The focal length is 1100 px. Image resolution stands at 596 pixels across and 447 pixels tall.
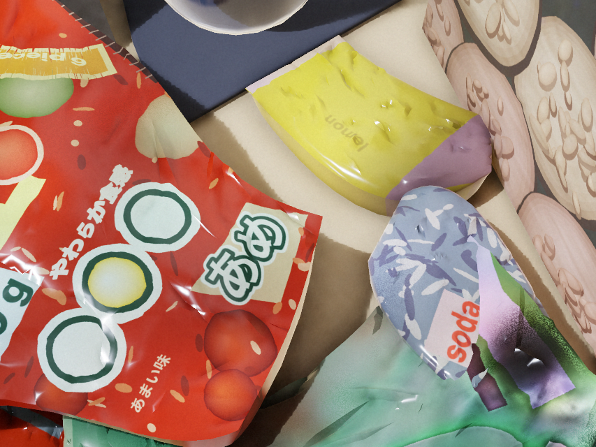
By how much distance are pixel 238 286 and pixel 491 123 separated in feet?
0.46

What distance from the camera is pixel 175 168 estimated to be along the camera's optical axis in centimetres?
41.3

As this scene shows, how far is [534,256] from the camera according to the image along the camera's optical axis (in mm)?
451

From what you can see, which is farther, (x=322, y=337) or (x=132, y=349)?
(x=322, y=337)

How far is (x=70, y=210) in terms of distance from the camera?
396mm

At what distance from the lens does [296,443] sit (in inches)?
15.32

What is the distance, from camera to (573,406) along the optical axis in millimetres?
363

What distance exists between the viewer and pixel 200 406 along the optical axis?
14.81 inches

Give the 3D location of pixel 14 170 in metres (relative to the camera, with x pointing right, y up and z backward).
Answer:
(-0.103, 0.019, -0.402)

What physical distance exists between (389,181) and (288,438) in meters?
0.11

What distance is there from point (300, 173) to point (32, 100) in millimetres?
118

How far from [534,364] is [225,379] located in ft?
0.35

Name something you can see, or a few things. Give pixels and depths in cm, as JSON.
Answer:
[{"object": "yellow sweet packet", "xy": [342, 144], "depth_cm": 45.2}]

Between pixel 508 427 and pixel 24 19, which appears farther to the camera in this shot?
pixel 24 19

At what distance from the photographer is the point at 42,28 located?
436 mm

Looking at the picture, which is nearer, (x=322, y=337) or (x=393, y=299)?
(x=393, y=299)

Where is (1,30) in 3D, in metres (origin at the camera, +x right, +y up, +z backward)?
(-0.117, 0.076, -0.434)

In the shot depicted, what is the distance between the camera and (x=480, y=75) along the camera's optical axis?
0.46 metres
